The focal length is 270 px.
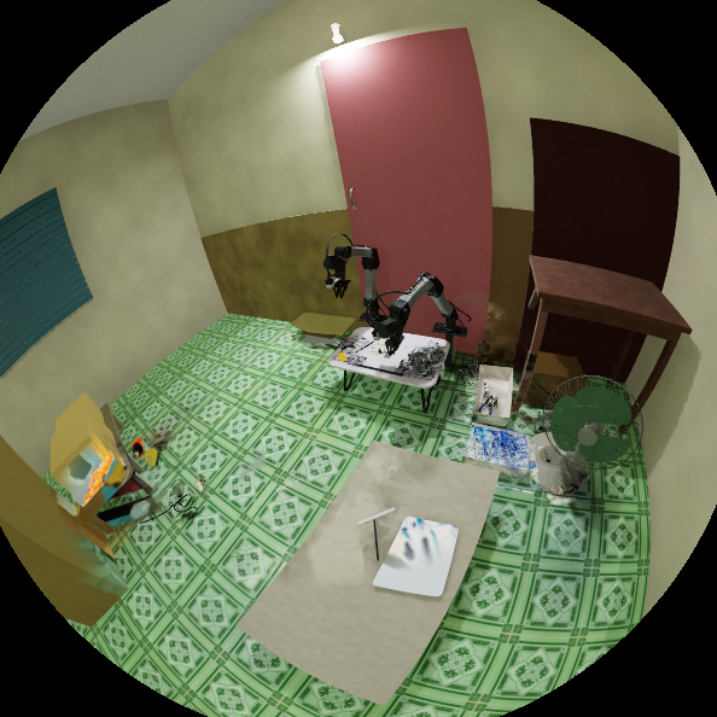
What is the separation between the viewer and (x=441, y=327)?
154.9cm

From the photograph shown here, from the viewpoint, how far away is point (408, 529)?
29.39 inches

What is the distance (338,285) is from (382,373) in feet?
1.733

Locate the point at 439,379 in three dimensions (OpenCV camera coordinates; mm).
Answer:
(489, 128, 1582)

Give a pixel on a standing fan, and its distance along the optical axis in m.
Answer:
(558, 456), 0.965 m

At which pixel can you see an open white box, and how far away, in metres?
(502, 377), 1.382 metres

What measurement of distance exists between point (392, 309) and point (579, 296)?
2.621 ft

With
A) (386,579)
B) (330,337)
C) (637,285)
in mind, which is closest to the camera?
(386,579)

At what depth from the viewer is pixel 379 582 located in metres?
0.617

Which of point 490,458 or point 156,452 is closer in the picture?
point 490,458

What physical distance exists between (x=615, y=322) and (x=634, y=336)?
2.065 feet

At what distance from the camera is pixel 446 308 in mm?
1373

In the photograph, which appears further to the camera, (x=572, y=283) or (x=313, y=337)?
(x=313, y=337)

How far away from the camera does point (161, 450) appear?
1376 millimetres

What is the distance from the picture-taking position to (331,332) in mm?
1962

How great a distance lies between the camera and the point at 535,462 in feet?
3.276

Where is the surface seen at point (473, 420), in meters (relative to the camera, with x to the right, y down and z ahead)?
(0.598, 0.325, 1.304)

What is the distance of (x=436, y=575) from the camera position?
60.6 centimetres

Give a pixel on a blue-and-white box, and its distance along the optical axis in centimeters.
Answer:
(513, 447), 107.5 centimeters

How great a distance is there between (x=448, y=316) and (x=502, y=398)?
1.794 feet
